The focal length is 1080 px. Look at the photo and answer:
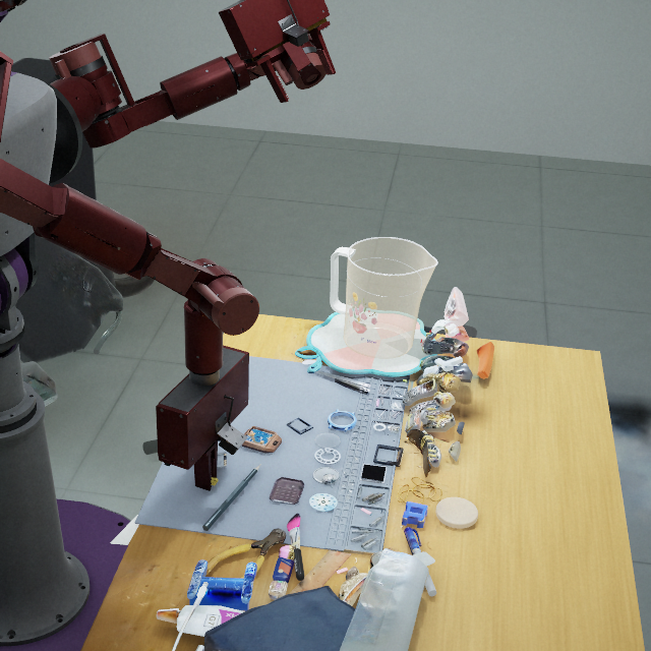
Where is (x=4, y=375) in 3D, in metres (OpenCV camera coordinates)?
(-0.513, 0.081, 1.727)

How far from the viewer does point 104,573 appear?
2072 millimetres

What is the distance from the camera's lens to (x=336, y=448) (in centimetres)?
152.3

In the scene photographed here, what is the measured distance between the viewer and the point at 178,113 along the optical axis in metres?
1.925

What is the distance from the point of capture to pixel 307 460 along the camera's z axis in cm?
149.6

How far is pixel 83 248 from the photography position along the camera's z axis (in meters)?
1.111

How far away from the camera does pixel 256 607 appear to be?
1.218 metres

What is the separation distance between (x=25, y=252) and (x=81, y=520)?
0.711m

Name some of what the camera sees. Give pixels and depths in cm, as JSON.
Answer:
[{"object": "yellow handled pliers", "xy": [275, 533], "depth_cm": 134.8}, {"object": "clear plastic pitcher", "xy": [379, 275], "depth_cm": 162.9}]

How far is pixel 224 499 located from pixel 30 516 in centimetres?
57.4

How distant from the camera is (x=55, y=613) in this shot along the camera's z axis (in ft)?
6.385

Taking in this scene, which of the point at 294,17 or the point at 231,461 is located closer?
the point at 231,461

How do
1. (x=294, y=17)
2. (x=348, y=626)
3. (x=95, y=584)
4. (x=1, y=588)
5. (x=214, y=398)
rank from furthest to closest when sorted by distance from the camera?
(x=95, y=584)
(x=1, y=588)
(x=294, y=17)
(x=214, y=398)
(x=348, y=626)

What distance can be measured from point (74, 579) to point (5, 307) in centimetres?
60.7

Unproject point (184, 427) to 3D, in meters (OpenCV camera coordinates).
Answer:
(-0.169, 0.123, 1.294)

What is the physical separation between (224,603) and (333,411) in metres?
0.435

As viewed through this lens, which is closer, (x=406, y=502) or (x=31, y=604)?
(x=406, y=502)

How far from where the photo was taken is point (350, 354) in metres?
1.719
